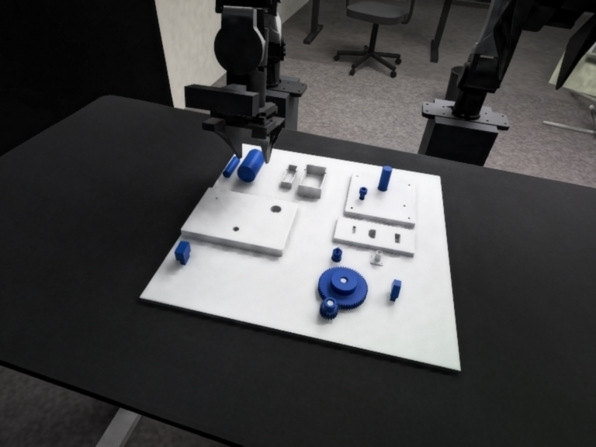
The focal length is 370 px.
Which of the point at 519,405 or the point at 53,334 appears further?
the point at 53,334

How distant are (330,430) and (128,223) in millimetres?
404

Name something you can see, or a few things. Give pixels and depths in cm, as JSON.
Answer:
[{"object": "thick blue cylinder", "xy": [244, 174], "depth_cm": 63.3}]

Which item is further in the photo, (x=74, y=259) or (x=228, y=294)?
(x=74, y=259)

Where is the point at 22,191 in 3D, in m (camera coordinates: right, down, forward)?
(-0.446, -0.052, 0.606)

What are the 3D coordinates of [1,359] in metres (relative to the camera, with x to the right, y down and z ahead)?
(-0.317, 0.145, 0.399)

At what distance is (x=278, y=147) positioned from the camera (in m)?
0.747

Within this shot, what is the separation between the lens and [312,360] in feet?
1.368

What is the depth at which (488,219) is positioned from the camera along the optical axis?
24.22 inches

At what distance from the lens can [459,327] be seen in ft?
1.504

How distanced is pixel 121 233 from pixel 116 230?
12 mm

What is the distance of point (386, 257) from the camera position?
20.91 inches

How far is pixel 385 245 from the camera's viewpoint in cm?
53.7

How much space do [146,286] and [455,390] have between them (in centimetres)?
38.4

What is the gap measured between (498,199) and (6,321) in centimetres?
74.1

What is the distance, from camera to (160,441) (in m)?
1.106

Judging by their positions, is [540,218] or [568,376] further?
[540,218]

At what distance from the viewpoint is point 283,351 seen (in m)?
0.423
